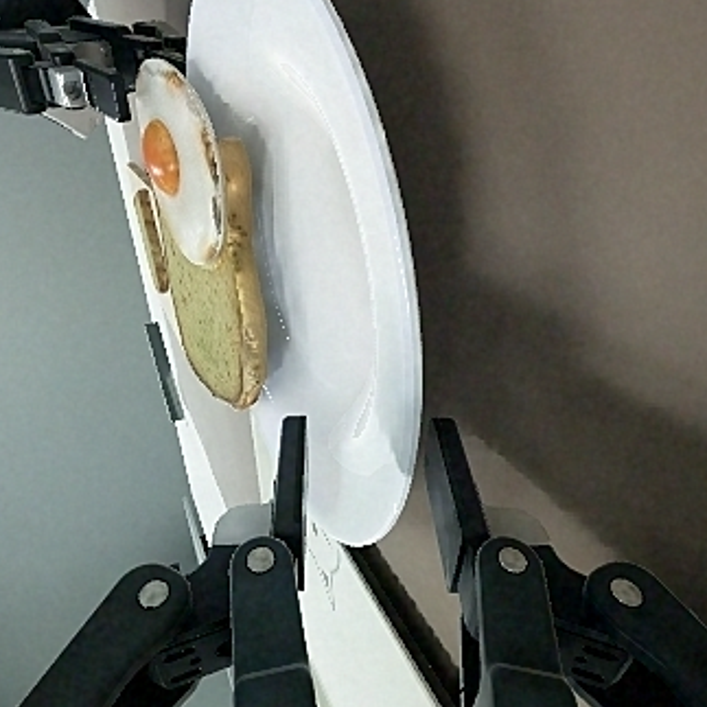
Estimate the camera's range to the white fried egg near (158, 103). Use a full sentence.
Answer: The white fried egg near (158, 103) lies at roughly 234 millimeters from the camera.
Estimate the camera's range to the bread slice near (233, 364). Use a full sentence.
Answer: The bread slice near (233, 364) lies at roughly 264 millimeters from the camera.
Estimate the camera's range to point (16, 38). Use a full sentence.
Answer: Point (16, 38) lies at roughly 258 millimeters from the camera.
